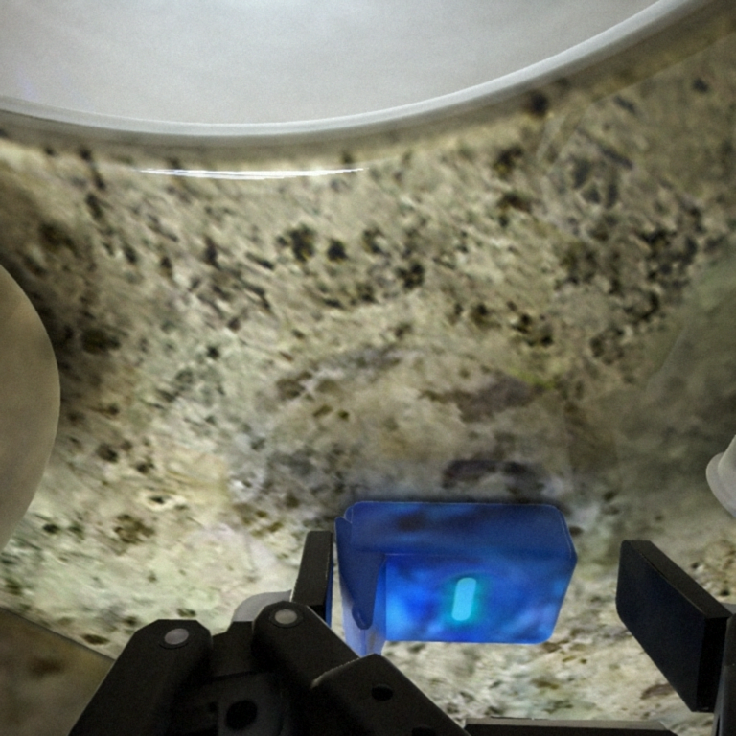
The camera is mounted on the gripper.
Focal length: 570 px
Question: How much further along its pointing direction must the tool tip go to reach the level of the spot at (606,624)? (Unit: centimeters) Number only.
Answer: 2

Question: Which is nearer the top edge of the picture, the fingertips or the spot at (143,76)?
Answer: the spot at (143,76)

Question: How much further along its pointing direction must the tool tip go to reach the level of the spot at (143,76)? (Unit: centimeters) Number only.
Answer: 4

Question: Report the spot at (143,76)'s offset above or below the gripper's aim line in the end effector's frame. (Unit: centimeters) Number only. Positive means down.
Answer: -14

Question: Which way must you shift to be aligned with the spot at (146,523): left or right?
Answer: left

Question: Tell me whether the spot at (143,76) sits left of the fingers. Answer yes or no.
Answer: yes

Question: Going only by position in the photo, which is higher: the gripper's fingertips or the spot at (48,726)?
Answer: the gripper's fingertips

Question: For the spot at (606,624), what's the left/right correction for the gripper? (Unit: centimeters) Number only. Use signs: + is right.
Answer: 5

